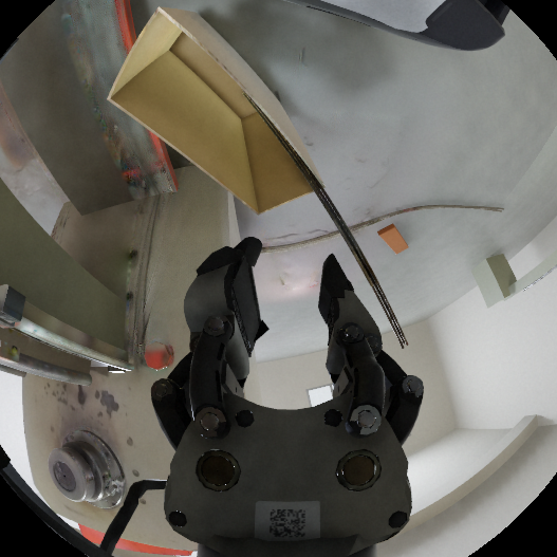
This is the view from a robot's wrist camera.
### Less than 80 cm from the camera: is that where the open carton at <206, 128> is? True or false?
true

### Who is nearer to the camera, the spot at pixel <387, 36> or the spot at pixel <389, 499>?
the spot at pixel <389, 499>

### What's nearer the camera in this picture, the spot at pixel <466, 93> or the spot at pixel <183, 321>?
the spot at pixel <183, 321>

